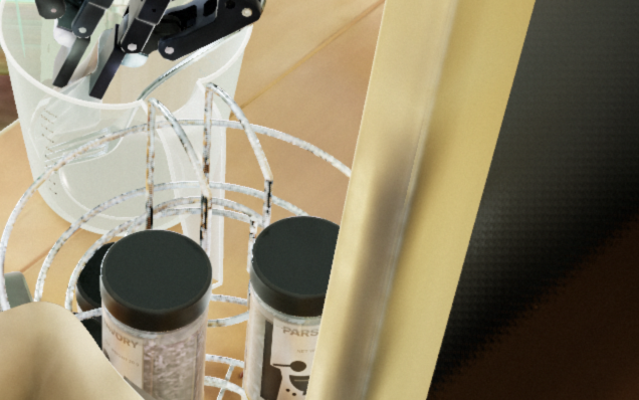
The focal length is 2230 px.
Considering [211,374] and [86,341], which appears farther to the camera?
[211,374]

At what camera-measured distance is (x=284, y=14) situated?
134.4cm

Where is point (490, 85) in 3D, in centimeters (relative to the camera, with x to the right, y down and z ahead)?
(4.7, -3.1, 61.3)

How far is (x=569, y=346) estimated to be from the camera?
34.98 inches

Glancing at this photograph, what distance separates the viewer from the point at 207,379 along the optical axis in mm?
1098

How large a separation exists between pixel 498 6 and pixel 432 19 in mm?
26

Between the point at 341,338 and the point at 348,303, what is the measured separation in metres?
0.018

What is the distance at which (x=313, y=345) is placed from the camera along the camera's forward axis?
916 millimetres

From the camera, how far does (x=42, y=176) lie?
1008mm

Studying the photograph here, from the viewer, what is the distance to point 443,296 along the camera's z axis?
69.3cm

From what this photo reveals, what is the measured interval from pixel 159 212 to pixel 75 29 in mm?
146

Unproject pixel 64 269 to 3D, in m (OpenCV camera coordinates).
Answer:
(-0.137, 0.037, 1.197)

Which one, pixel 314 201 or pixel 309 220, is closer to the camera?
pixel 309 220

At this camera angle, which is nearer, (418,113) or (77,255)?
(418,113)

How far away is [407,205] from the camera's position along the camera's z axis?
618 millimetres

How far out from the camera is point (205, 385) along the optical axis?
1.152 meters

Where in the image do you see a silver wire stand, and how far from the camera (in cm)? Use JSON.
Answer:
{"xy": [205, 189], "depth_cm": 90.0}

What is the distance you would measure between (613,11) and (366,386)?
0.138 metres
